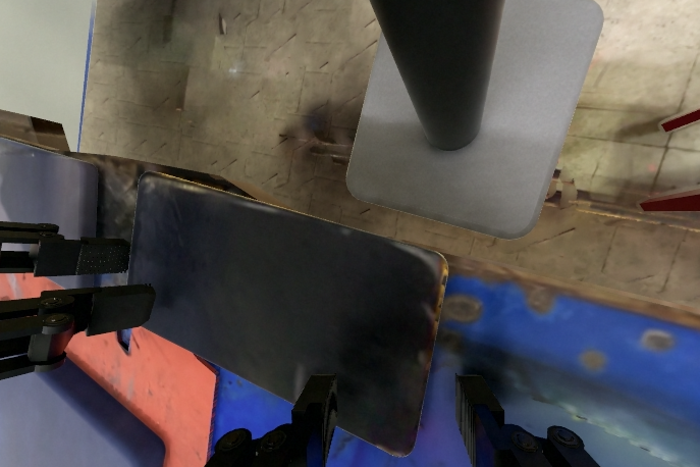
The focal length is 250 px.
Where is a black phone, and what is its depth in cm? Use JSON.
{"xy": [203, 257], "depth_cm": 11.6}
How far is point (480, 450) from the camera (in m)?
0.07
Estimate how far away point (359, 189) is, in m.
0.65
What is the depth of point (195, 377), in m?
0.13
